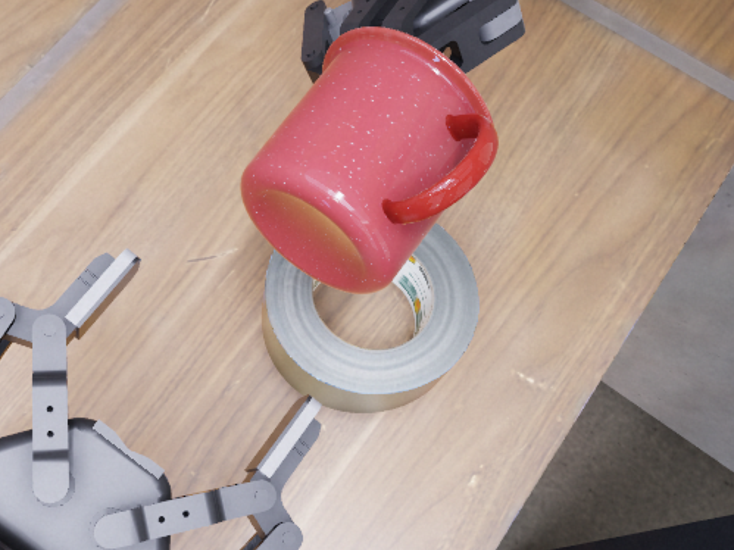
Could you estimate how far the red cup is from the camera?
11.5 inches

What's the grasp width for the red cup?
4.3 inches

